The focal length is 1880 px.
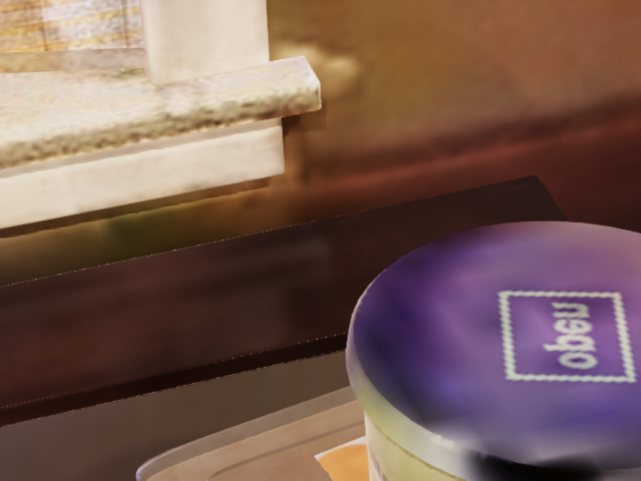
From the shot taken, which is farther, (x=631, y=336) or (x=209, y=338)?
(x=209, y=338)

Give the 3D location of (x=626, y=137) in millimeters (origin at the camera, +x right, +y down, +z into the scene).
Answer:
(221, -74, 1357)

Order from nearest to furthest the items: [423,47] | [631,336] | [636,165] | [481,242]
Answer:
[631,336]
[481,242]
[423,47]
[636,165]

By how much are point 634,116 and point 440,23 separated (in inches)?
7.15

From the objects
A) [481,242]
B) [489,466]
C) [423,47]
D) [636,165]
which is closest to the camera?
[489,466]

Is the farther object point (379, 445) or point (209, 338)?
point (209, 338)

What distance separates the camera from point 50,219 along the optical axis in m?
1.250

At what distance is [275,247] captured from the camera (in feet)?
3.926

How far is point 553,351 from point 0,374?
2.365 feet

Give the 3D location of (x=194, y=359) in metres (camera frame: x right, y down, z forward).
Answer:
(-0.074, 0.070, 1.108)

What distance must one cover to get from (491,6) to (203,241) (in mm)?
253

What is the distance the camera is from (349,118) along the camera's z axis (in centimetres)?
127.6

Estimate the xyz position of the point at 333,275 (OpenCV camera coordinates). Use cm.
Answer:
(0.8, 2.2, 117.0)

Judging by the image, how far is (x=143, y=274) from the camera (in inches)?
46.41

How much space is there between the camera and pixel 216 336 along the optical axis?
1125mm

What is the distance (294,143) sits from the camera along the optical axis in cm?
127.4

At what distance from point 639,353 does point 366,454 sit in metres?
0.095

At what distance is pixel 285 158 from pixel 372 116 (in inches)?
2.57

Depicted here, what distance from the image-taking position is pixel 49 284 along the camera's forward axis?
1174 millimetres

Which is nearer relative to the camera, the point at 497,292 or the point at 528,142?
the point at 497,292

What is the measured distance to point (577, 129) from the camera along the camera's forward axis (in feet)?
4.396

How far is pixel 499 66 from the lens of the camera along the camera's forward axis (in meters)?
1.289

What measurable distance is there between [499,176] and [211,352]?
320 mm
